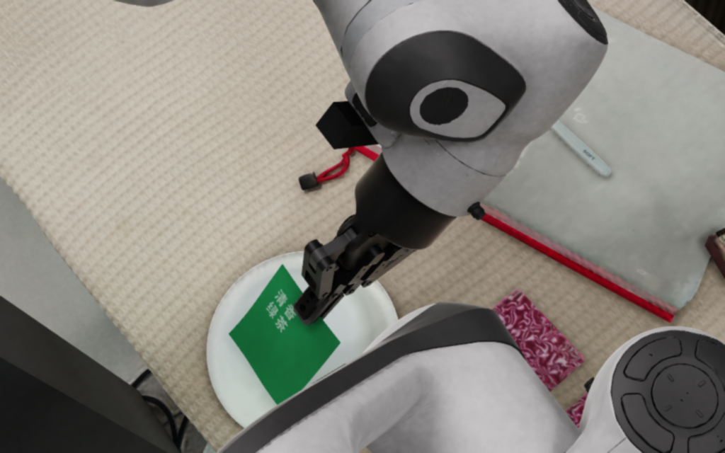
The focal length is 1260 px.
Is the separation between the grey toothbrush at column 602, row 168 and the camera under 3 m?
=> Yes.
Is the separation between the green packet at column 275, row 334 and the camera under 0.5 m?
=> No.
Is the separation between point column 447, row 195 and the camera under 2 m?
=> Yes.
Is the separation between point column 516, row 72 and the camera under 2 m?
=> Yes.
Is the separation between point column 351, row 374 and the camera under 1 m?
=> Yes.
